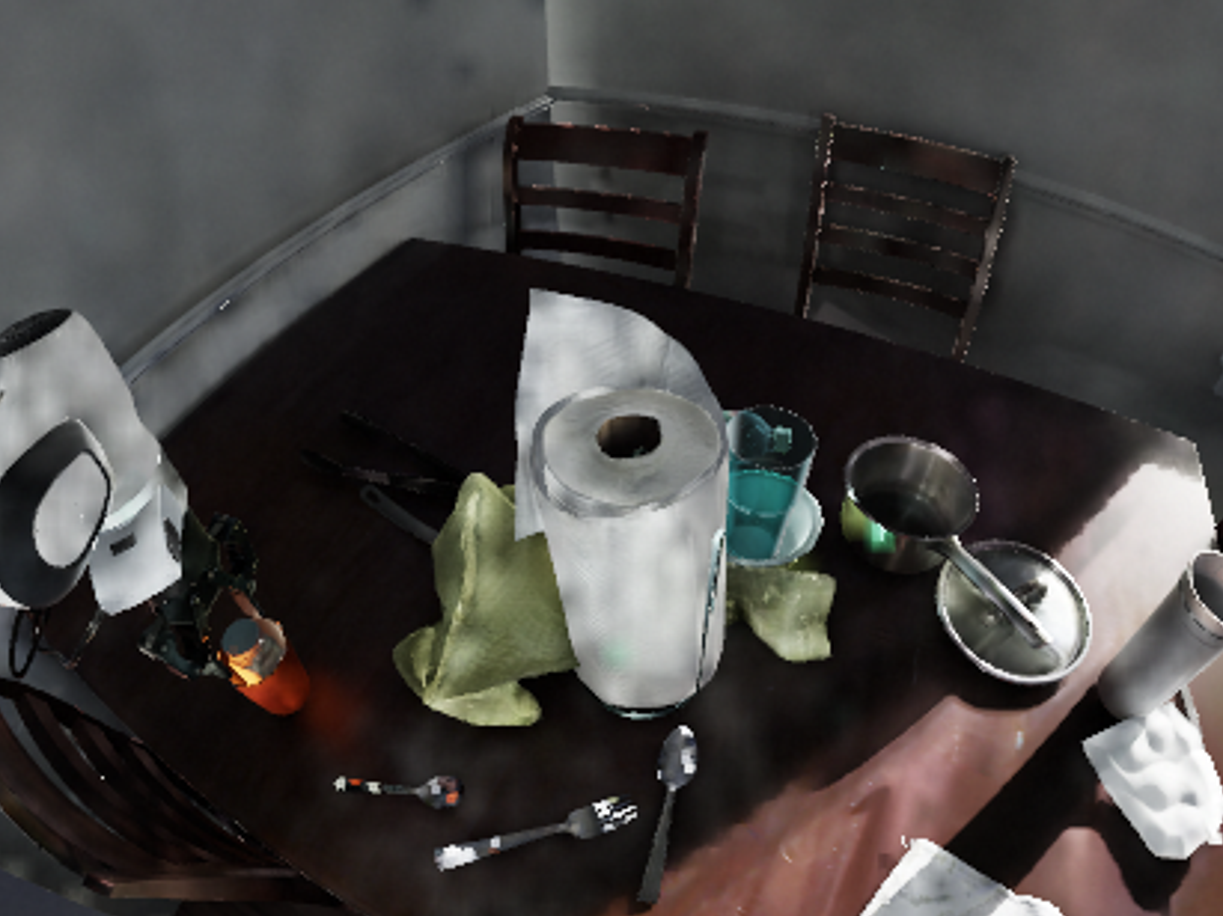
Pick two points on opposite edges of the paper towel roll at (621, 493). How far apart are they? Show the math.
Real span ≈ 34.4 cm
Edge pixels: (621, 309), (621, 704)
Apparent span = 704 - 309 = 395 px
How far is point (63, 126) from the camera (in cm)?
51.8
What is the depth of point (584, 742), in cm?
59.7
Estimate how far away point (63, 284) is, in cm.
60.7
